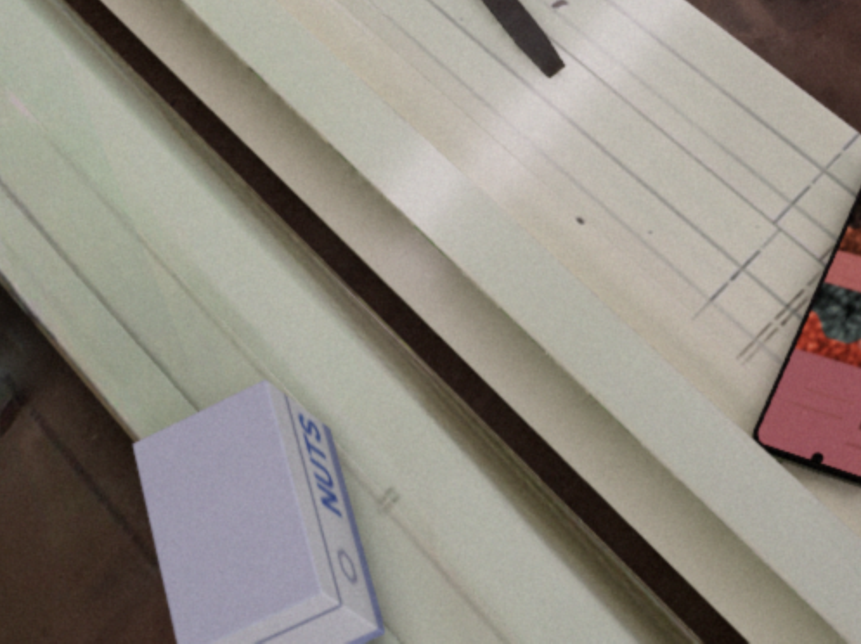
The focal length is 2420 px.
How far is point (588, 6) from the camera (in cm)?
137.2
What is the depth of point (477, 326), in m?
1.317
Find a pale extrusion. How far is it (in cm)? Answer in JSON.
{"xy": [141, 395], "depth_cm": 139.7}
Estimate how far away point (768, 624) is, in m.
1.173
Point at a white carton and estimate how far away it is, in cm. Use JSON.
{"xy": [300, 572], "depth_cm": 121.4}
